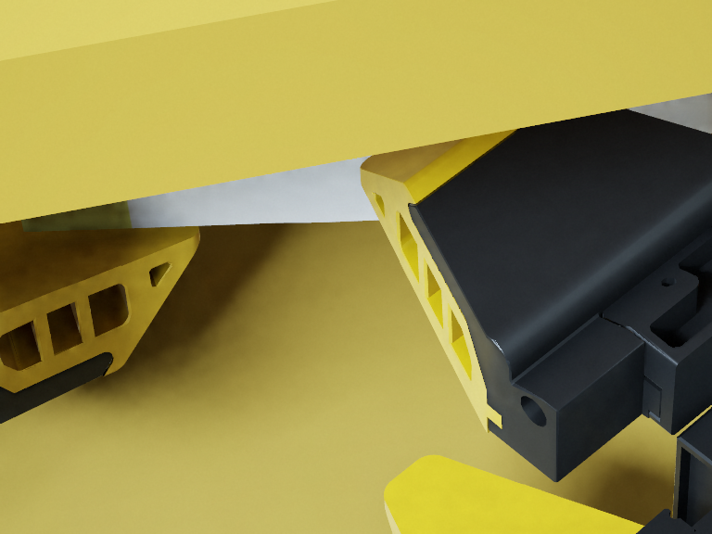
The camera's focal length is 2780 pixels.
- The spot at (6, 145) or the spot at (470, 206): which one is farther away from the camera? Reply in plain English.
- The spot at (470, 206) is further away.
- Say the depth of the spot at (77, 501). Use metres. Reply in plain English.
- Roughly 0.659 m from the viewpoint.
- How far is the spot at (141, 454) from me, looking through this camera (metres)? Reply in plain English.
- About 0.667 m.
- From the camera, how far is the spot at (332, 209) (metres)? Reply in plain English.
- It's roughly 0.627 m from the lens.
